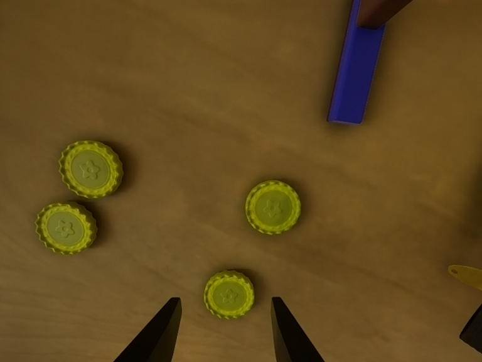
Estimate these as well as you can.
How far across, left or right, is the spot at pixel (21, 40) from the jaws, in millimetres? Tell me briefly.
From here, 106 millimeters left.

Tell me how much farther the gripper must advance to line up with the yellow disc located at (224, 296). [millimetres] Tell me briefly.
26 millimeters more.

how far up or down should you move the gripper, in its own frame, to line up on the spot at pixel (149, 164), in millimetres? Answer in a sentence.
The up/down move of the end effector in its own frame that lines it up with the spot at pixel (149, 164) is 59 millimeters up.

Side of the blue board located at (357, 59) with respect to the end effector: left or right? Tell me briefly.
Right, I think.

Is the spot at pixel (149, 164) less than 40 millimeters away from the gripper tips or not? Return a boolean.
False

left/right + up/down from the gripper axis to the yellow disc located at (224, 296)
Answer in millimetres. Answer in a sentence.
The gripper should go 3 millimeters left and 24 millimeters down.

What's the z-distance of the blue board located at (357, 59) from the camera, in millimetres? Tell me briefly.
91 millimeters from the camera.

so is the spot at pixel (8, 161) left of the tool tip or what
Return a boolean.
True

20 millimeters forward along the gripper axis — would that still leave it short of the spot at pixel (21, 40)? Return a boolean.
True

